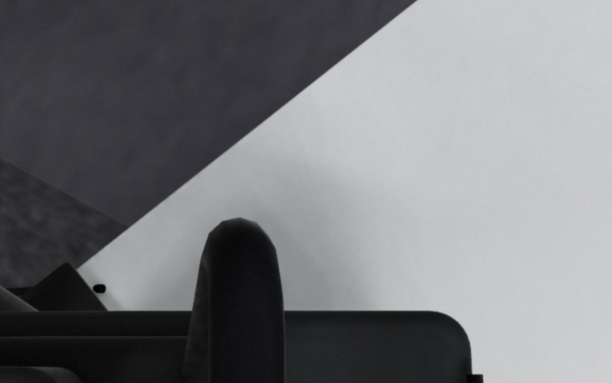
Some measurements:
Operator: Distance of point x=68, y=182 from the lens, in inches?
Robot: ~54.4 in
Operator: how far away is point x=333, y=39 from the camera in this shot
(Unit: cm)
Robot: ~145.6 cm
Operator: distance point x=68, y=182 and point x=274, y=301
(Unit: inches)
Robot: ~50.0 in
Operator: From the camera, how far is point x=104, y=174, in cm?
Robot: ~138.5 cm
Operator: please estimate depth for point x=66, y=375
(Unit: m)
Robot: ~0.243 m
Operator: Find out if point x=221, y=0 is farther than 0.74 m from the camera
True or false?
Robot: True
